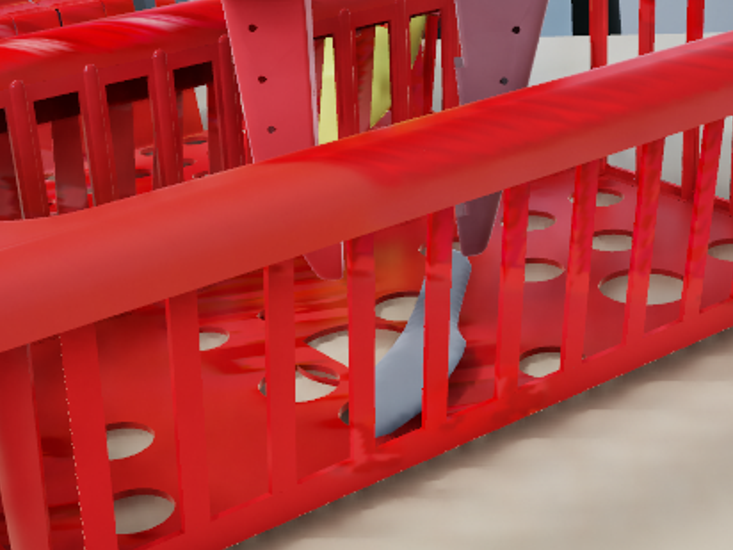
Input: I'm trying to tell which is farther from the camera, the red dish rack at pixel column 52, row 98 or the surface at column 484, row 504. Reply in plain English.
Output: Out of the red dish rack at pixel column 52, row 98 and the surface at column 484, row 504, the one further from the camera is the red dish rack at pixel column 52, row 98.
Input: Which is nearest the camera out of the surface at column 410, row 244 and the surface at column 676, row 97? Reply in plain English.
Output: Between the surface at column 410, row 244 and the surface at column 676, row 97, the one closer to the camera is the surface at column 676, row 97.
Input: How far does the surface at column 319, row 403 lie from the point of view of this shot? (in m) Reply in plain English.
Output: The distance from the camera to the surface at column 319, row 403 is 0.266 meters.
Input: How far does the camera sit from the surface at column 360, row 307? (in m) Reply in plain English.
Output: The depth of the surface at column 360, row 307 is 0.221 meters.
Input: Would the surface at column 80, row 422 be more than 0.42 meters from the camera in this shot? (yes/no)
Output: no
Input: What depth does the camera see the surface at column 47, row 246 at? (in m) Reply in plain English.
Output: The estimated depth of the surface at column 47, row 246 from the camera is 0.172 meters.
